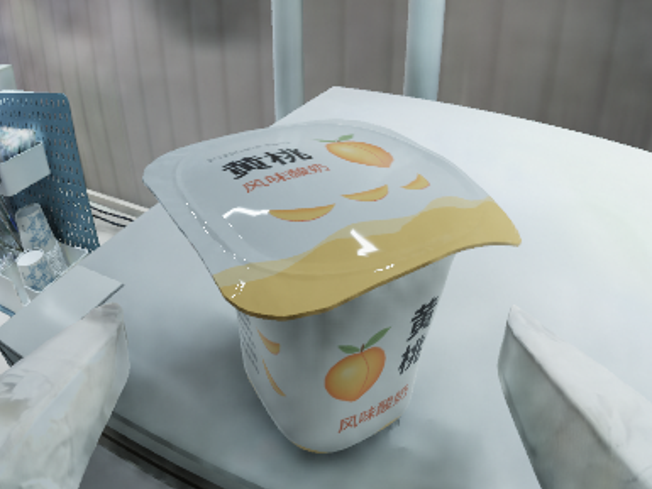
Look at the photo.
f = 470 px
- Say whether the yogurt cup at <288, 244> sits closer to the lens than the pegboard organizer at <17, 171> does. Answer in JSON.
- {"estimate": true}
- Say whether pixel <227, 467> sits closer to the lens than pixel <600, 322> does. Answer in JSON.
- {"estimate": true}
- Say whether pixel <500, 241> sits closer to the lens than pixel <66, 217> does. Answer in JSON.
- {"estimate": true}
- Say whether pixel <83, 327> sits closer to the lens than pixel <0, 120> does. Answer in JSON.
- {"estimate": true}
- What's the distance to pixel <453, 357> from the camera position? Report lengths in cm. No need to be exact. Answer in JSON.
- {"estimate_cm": 13}
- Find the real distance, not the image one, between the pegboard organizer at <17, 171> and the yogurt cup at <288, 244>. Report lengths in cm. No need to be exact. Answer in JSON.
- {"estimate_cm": 76}
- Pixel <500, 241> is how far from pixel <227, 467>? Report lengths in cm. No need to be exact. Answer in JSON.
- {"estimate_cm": 8}
